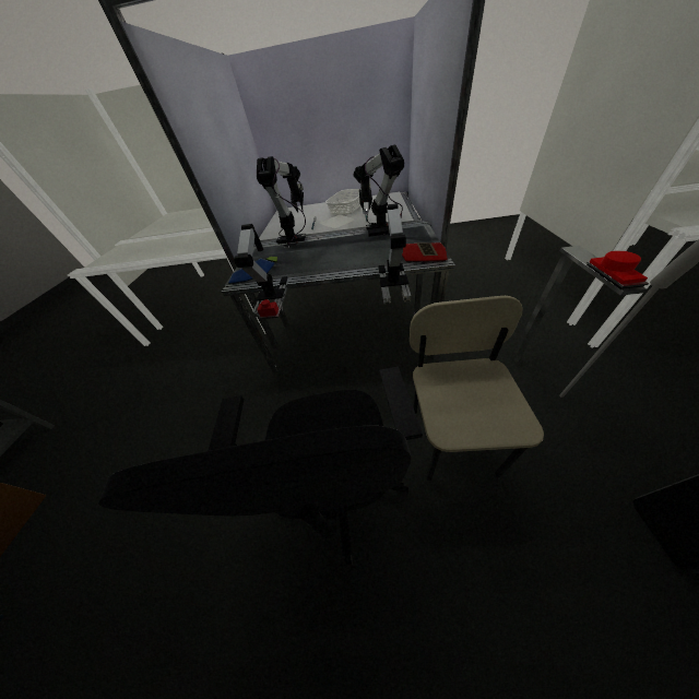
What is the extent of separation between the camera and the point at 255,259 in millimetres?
1548

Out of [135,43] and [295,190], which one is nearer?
[135,43]

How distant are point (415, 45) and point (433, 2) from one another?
1.375ft

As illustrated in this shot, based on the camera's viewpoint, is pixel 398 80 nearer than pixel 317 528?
No

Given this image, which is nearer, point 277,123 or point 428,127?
point 428,127

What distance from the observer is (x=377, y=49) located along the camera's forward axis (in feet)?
5.260

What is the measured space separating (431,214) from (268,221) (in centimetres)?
133.5

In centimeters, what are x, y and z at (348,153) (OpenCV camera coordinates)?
(-0.4, -157.7, 198.5)

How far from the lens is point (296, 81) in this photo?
1.703 m

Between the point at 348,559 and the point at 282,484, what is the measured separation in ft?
3.037

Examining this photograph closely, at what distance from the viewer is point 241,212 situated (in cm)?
163.3

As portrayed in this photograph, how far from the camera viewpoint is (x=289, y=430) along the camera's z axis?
1.010m

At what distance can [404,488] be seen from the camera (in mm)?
1188

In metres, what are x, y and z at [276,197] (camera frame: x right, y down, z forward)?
(-0.426, -0.893, 1.447)

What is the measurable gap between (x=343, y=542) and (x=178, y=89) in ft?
7.055

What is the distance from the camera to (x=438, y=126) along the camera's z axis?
1279mm

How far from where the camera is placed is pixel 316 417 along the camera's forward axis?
1036mm
